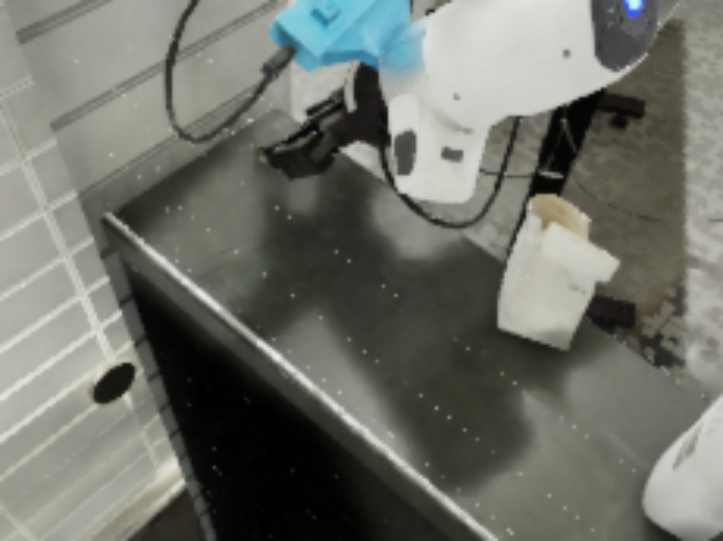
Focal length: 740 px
In camera coordinates, the white packet at (549, 317) has a depth of 583mm.
Edge to edge, the white packet at (549, 317) spans 68mm.
